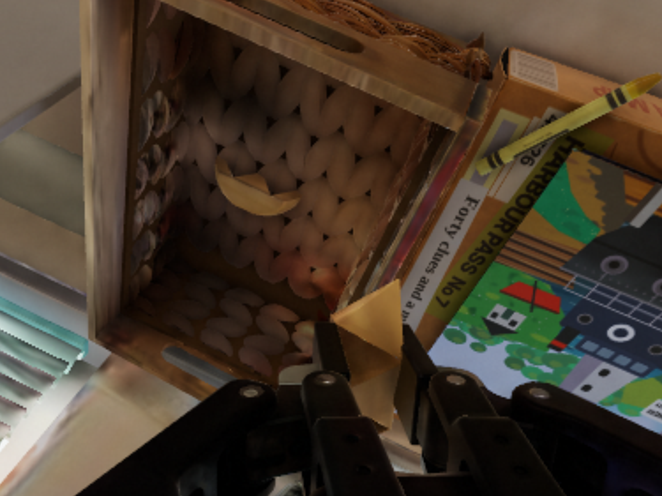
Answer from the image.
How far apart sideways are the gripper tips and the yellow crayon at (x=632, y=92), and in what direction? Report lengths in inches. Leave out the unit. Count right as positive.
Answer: 5.4
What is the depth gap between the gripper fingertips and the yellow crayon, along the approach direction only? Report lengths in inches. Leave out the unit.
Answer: 3.5
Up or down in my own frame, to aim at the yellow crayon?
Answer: up
